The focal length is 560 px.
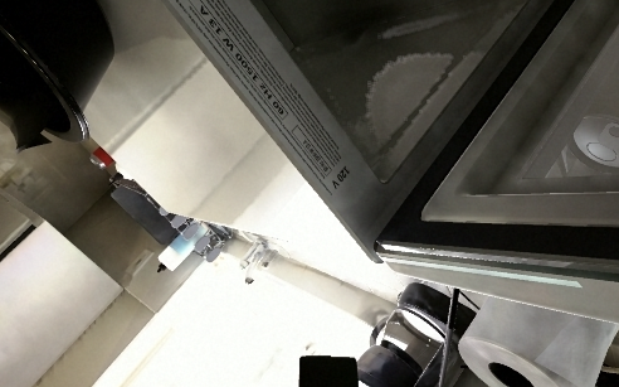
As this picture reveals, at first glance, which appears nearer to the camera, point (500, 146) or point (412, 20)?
point (500, 146)

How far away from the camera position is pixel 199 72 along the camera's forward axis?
0.283 meters

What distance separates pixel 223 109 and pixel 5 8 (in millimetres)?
107

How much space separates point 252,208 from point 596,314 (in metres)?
0.244

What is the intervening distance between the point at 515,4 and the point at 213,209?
0.285 m

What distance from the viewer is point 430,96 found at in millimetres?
383

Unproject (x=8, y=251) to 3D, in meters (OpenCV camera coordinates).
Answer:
(-0.923, 0.178, 1.706)

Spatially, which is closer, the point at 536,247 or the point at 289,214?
the point at 536,247

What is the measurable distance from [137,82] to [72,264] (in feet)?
5.438

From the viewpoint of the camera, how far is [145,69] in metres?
0.328

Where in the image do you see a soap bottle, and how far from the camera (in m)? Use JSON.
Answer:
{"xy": [181, 251], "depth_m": 1.775}

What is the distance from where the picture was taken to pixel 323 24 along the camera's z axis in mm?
621

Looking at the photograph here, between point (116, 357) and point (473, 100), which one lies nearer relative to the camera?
point (473, 100)

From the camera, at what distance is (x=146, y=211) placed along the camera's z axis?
6.488 feet

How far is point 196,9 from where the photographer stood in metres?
0.261

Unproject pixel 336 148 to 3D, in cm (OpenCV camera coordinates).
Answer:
(1.5, -2.5, 31.0)

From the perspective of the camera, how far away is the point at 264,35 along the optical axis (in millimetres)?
281

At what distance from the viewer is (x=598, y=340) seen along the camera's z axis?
1.214 ft
